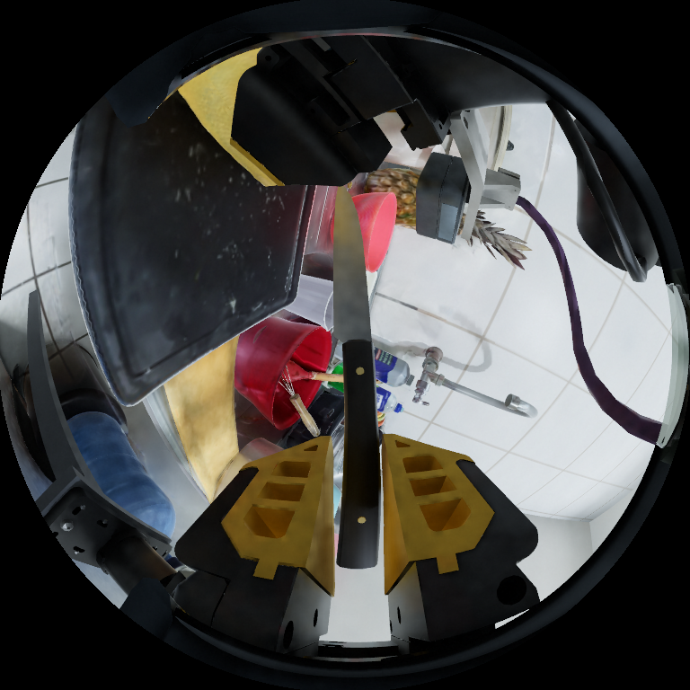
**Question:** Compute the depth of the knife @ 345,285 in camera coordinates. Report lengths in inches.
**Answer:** 4.2

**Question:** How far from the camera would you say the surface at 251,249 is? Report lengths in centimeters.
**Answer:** 18.6

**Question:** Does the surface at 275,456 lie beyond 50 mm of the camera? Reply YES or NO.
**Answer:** YES

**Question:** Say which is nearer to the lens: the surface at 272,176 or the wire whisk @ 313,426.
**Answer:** surface at 272,176

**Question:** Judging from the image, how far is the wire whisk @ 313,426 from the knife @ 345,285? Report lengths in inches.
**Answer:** 17.7

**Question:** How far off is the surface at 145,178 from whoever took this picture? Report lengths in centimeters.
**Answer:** 7.2

